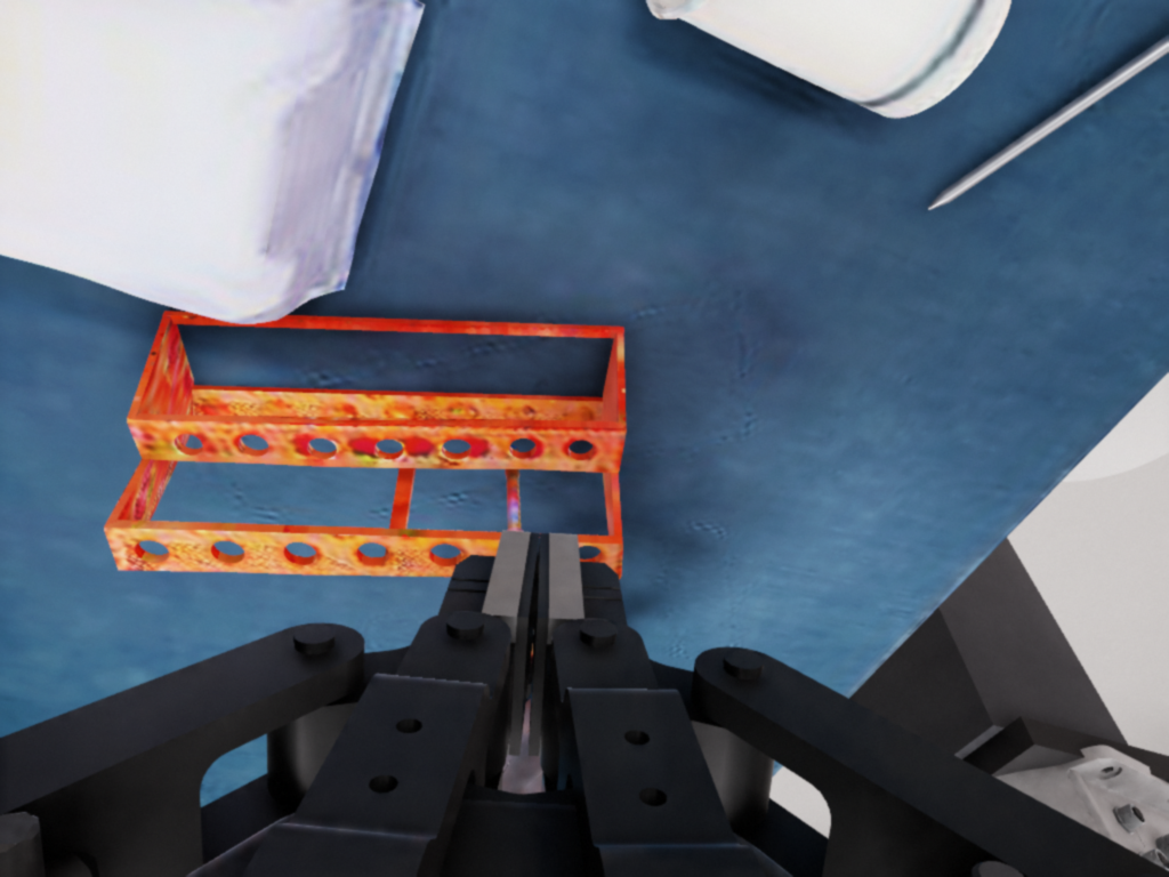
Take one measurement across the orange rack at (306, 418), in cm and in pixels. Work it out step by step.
Physical size ≈ 17.8 cm
Opposite edges: (134, 440), (622, 454)
Size in pixels = √((622 − 134)² + (454 − 440)²) = 488 px
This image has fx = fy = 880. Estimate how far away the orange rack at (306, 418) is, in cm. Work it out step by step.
Depth = focal length × physical size ÷ size in pixels = 880 × 17.8 ÷ 488 = 32.1 cm
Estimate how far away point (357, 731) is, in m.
0.084
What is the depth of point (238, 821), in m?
0.106
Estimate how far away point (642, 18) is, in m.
0.290
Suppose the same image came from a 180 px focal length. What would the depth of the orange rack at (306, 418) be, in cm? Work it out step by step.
Depth = focal length × physical size ÷ size in pixels = 180 × 17.8 ÷ 488 = 6.6 cm
